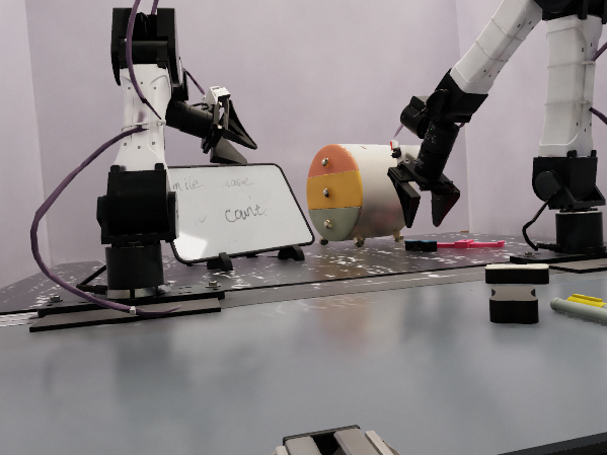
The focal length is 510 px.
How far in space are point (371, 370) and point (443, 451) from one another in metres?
0.108

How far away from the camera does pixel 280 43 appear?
1.438 m

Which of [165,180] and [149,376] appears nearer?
[149,376]

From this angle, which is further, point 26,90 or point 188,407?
point 26,90

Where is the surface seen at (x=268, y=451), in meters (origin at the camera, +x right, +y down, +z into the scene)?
(-0.015, 0.096, 0.218)

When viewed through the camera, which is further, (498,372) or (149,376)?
(149,376)

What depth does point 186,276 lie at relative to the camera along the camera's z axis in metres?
0.859

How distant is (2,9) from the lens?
3.767 feet

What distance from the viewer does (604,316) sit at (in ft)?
1.243

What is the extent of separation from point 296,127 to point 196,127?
1.523ft

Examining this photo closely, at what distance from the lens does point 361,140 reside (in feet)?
4.959

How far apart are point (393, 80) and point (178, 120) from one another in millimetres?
745

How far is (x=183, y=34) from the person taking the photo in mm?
1367

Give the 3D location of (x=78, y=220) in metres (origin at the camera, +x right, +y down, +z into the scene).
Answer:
(-0.577, -0.018, 1.322)

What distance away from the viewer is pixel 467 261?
80.7 cm

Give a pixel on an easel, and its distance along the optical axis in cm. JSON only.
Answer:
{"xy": [293, 251], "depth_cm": 99.0}

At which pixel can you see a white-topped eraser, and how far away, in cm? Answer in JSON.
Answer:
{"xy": [525, 272], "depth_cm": 57.5}

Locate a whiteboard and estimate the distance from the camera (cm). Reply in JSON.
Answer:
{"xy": [242, 224], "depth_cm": 97.4}

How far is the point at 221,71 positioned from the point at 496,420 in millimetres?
1312

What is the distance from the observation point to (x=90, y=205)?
1327 mm
